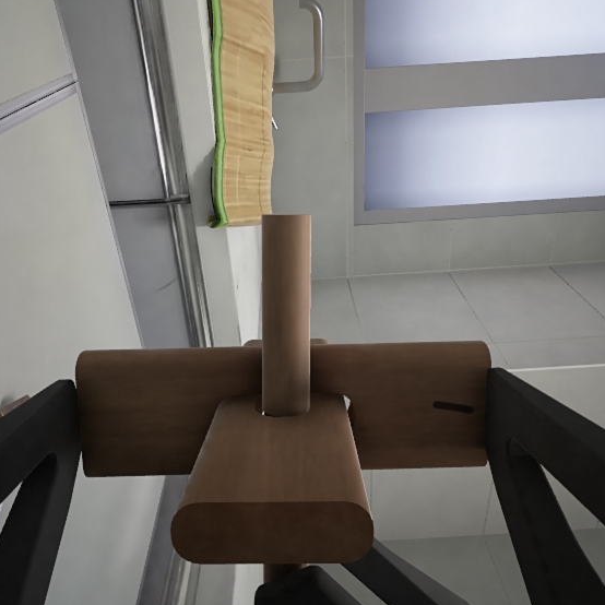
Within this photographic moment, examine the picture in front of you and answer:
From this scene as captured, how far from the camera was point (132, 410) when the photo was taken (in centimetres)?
11.1

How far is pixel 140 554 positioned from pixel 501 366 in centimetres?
81.4

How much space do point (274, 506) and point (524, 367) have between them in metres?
1.168

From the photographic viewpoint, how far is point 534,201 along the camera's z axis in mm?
1439

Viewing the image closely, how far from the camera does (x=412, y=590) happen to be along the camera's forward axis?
0.467 ft

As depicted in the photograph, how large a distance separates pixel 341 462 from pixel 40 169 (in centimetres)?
47.5

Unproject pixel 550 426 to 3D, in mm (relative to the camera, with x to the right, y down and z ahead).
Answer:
(41, 21, 87)

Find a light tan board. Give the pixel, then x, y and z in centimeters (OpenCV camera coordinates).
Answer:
[247, 36], at (-8.6, -41.3, 78.2)

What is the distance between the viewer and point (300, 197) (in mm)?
1398

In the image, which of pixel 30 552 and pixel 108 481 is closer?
pixel 30 552

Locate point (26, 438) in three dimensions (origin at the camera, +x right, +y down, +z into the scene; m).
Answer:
(-0.047, 0.023, 0.088)

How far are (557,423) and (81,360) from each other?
0.093m

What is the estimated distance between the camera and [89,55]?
0.691m

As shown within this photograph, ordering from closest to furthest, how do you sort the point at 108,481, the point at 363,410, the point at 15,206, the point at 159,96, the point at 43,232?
the point at 363,410 → the point at 15,206 → the point at 43,232 → the point at 108,481 → the point at 159,96

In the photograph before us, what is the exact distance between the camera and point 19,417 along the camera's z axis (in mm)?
89

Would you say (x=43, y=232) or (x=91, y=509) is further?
(x=91, y=509)

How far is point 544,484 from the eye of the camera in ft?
0.330

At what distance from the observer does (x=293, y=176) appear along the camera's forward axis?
1.369 metres

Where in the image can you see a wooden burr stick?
(420, 382)
